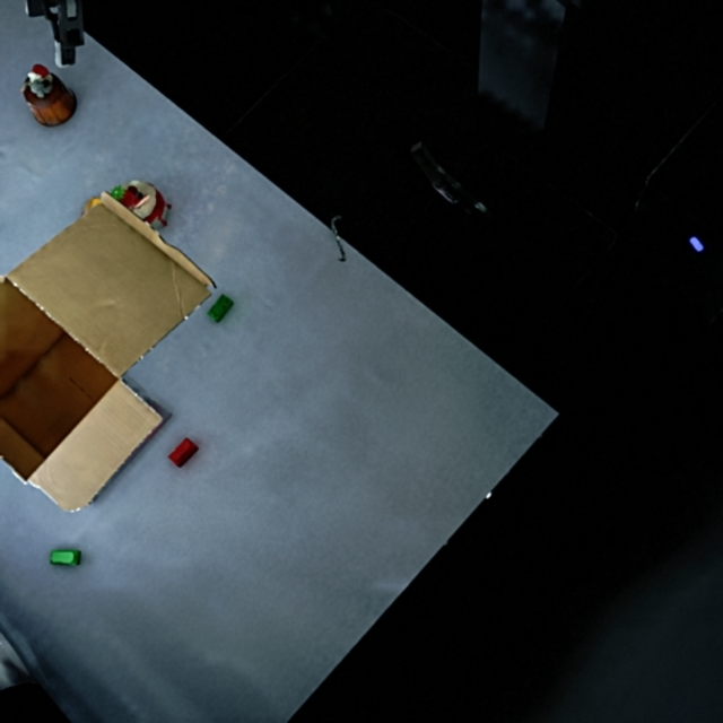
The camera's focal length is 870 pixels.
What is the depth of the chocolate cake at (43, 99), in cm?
118.1
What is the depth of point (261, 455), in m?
1.02
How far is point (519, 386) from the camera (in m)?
1.01
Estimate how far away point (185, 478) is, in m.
1.02
